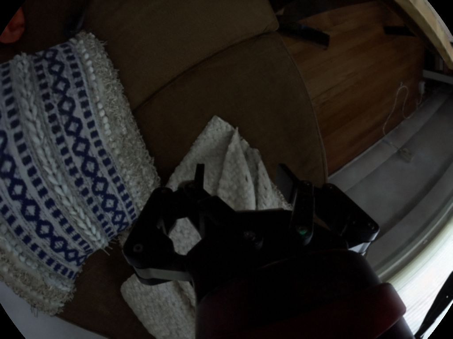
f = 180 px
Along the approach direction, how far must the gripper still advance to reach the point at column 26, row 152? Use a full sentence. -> The point at column 26, row 152 lies ahead of the gripper tips, along the gripper axis, by 2.6 cm.
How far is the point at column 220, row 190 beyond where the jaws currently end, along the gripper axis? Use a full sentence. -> Along where the gripper points, the separation between its tips and the point at column 220, row 190 is 18.3 cm.
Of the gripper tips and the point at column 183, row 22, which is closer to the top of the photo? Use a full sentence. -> The point at column 183, row 22 is closer to the top edge than the gripper tips.
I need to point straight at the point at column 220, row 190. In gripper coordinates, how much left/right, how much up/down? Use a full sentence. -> The in-plane displacement from the gripper axis to the point at column 220, row 190 amounts to 0.9 cm to the left and 13.9 cm down.
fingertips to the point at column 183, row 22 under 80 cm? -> yes
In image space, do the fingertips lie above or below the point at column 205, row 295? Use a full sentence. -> In the photo, the fingertips are above the point at column 205, row 295.
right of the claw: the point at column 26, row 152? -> no
